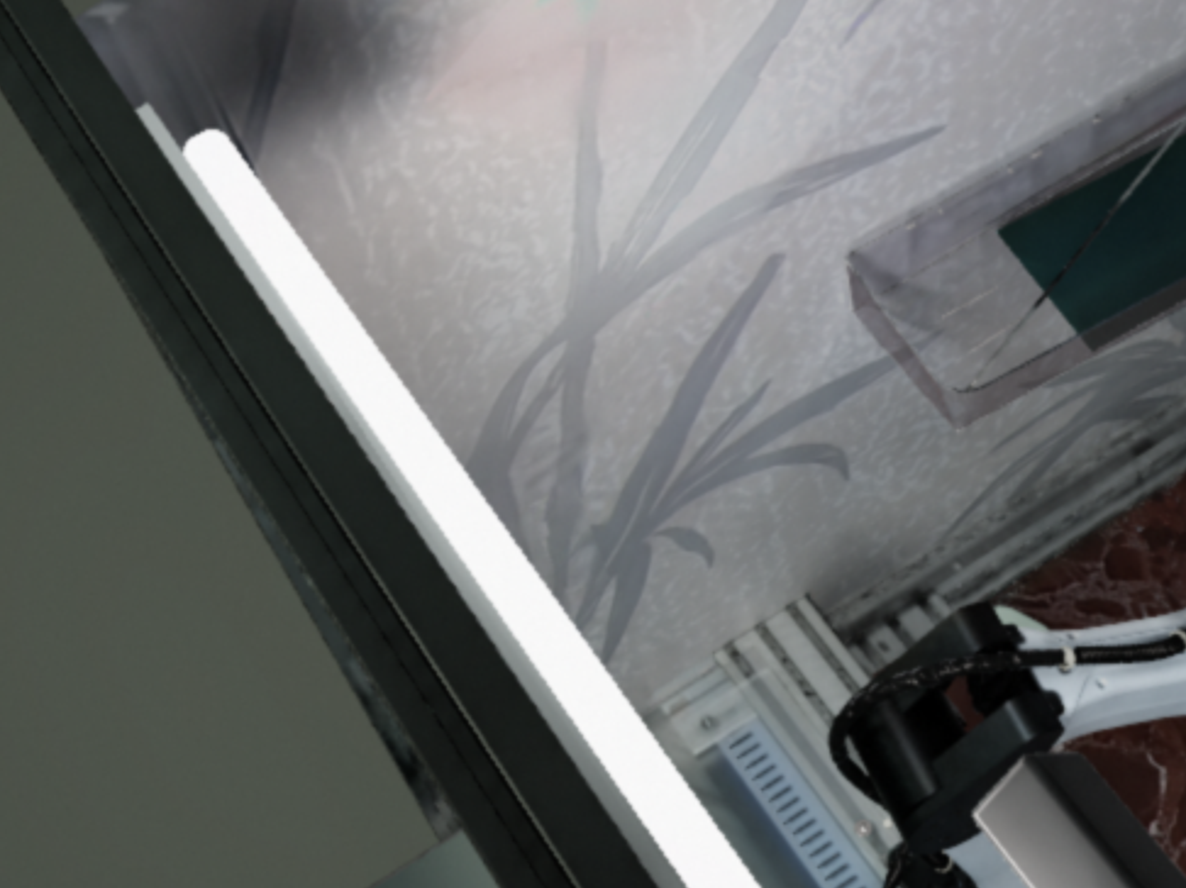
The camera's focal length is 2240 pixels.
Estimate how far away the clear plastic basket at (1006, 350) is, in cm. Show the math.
Physical size ≈ 14.4 cm
Edges: (1053, 139), (1156, 322)
Apparent size = √((1156 - 1053)² + (322 - 139)²) = 210 px
Depth = focal length × physical size / apparent size = 2240 × 14.4 / 210 = 153.6 cm
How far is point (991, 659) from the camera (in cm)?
125.2
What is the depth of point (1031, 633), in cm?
128.5
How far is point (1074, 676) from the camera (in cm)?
127.2
